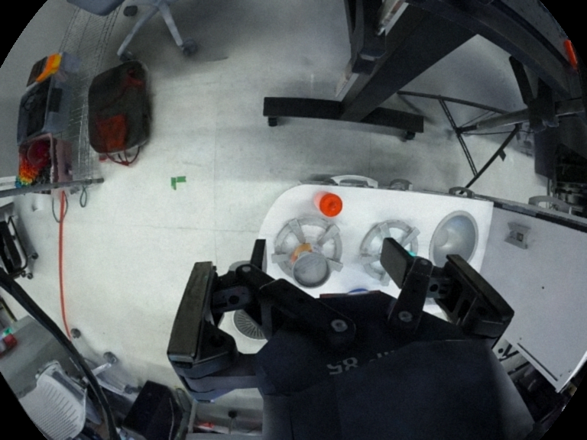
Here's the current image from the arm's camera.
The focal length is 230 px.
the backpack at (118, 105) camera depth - 25.8 inches.
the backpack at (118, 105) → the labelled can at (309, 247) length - 37.4 inches.
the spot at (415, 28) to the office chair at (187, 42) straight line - 35.1 inches.
